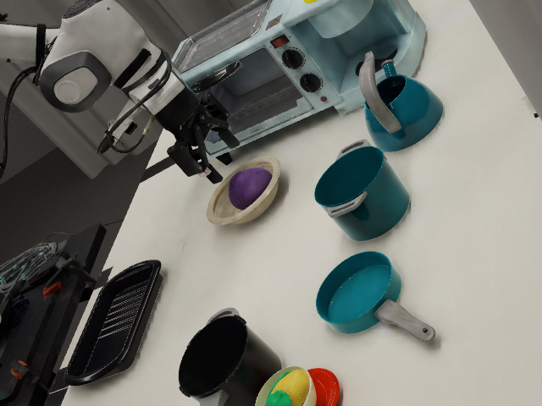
1. From this vantage point, how far off is the teal pot seen at (357, 208)? In m, please.
1.06 m or so.
2. Measure the teal kettle seen at (396, 114) to the purple eggplant seen at (246, 181), straight line. In m, please.
Somewhere around 0.28 m.
3. Please identify which of the teal frying pan seen at (347, 288) and the black baking tray seen at (95, 356) is nearest the camera.
It's the teal frying pan.
4. Give the depth of the purple eggplant seen at (246, 181) relative to the camera. In m, please.
The depth is 1.31 m.
